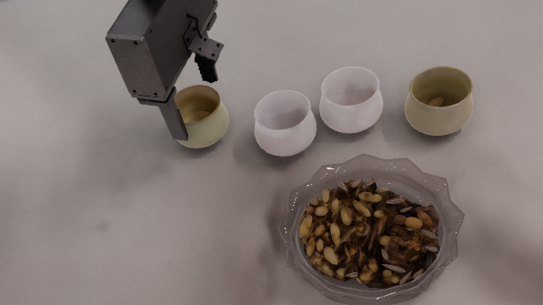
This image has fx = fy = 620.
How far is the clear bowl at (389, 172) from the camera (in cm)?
63.1
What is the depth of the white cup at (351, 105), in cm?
78.0
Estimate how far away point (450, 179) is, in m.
0.71
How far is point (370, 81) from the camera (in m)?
0.77
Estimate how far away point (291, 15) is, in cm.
93.4
